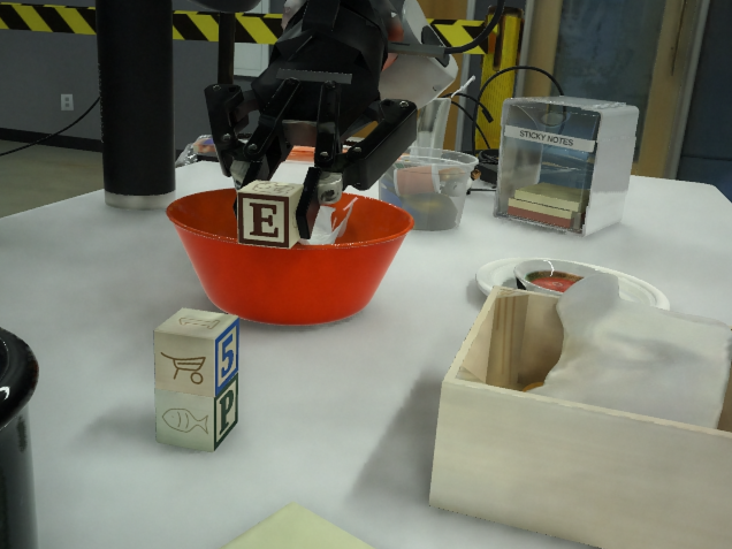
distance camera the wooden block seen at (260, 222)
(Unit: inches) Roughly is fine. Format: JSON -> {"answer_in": 15}
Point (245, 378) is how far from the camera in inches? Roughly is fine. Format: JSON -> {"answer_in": 16}
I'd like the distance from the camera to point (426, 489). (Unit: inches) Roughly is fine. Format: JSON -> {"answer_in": 13}
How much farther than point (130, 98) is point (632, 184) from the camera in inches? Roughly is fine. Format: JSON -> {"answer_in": 16}
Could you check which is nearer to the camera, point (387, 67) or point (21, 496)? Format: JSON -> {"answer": "point (21, 496)"}
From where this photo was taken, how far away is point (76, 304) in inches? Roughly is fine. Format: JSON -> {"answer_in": 20}
